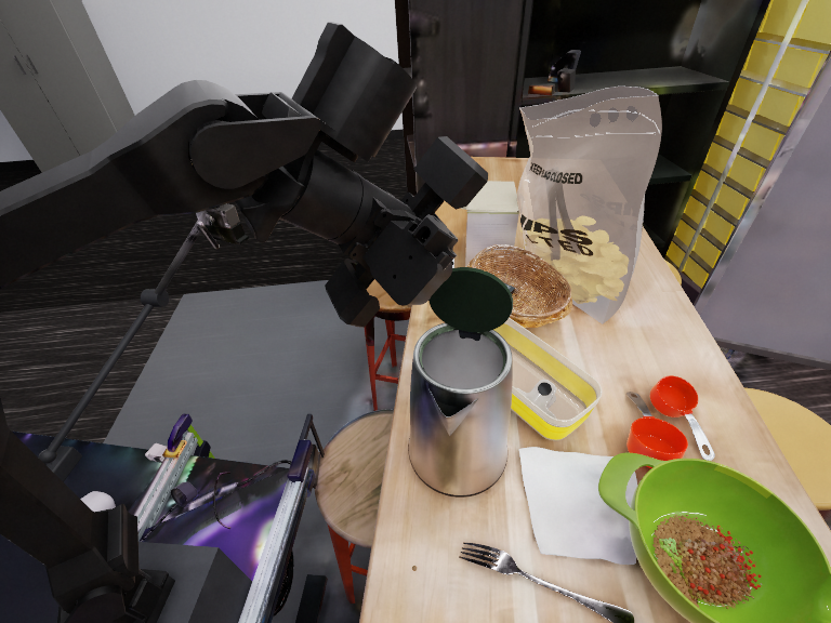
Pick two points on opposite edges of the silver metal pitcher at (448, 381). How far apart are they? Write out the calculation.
Real span ≈ 12.1 cm
Edges: (411, 380), (512, 384)
Span in pixels = √((512 − 411)² + (384 − 380)²) = 101 px
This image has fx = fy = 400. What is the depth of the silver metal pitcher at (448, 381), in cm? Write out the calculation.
Distance from the camera = focal length × real span / span in pixels = 400 × 12.1 / 101 = 47.9 cm
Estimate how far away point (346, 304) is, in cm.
37.6
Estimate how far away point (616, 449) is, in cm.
62.0
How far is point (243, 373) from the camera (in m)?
2.05
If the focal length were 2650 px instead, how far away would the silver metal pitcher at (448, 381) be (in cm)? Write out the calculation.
Distance from the camera = focal length × real span / span in pixels = 2650 × 12.1 / 101 = 317.5 cm
